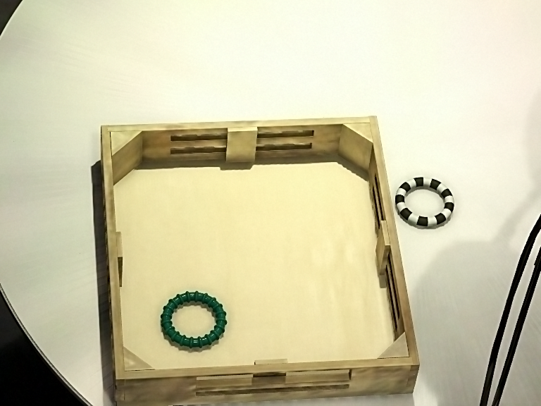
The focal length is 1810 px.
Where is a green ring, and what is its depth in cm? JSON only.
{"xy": [166, 318], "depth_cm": 173.7}
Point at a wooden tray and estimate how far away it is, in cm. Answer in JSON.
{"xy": [289, 237], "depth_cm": 181.8}
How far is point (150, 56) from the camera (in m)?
1.955
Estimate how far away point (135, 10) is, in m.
1.994
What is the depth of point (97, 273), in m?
1.779
